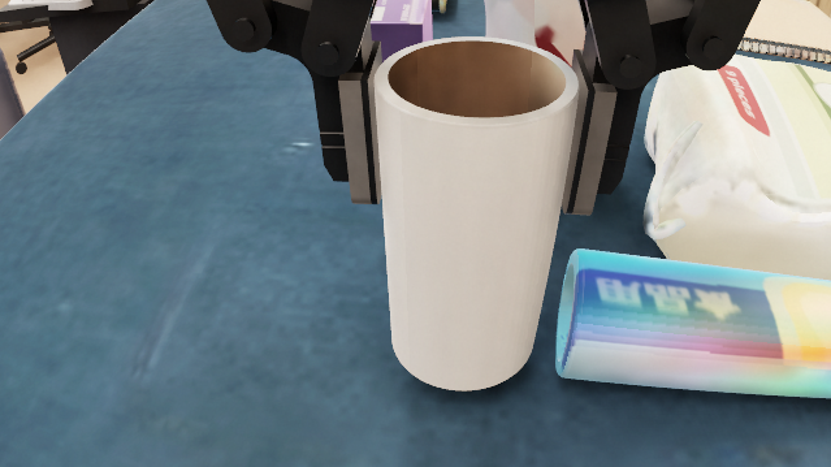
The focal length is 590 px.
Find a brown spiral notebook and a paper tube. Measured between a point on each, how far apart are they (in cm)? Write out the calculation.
Brown spiral notebook: pixel (787, 20), depth: about 44.1 cm
Paper tube: pixel (483, 172), depth: about 12.4 cm
Gap across the image: about 39.4 cm
Depth gap = 44.1 - 12.4 = 31.7 cm
Total distance = sqrt(gap across the image^2 + depth gap^2) = sqrt(39.4^2 + 31.7^2) = 50.6 cm
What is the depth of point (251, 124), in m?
0.338
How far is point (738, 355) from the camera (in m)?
0.159
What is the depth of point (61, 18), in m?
0.572
